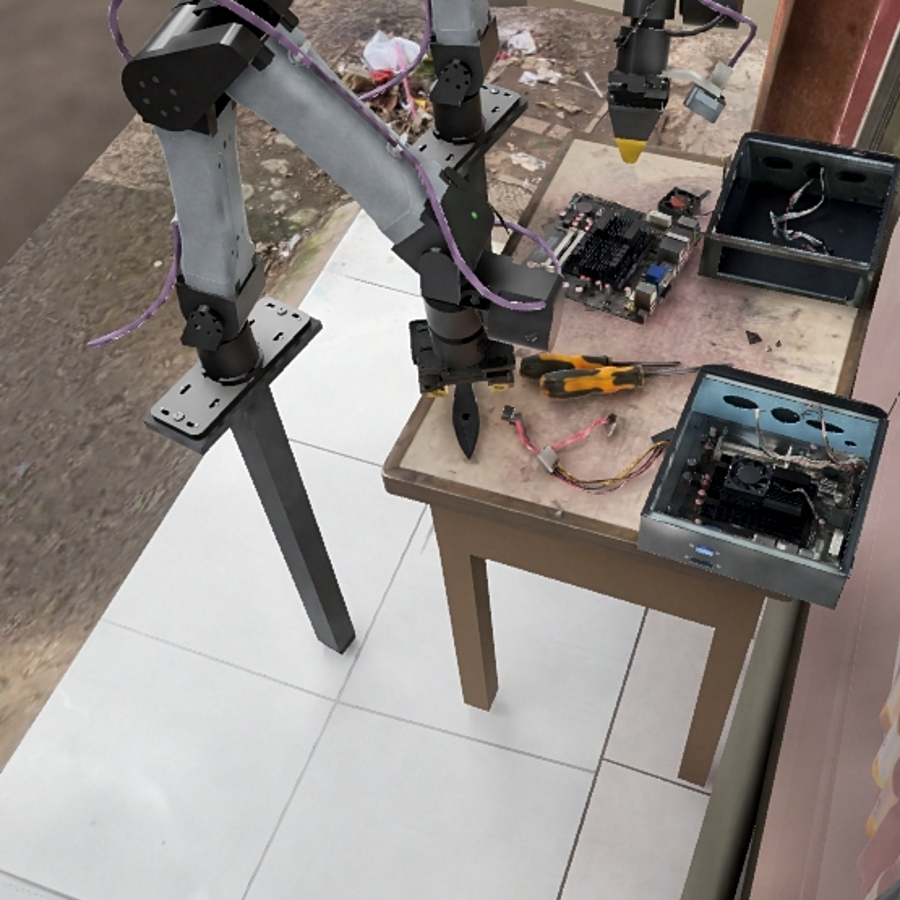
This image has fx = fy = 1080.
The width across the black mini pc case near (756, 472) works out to 7.5 inches.
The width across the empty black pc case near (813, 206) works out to 7.4 inches.
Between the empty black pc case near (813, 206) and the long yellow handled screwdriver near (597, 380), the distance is 15.7 inches.
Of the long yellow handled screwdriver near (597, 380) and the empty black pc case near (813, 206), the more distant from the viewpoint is the empty black pc case.
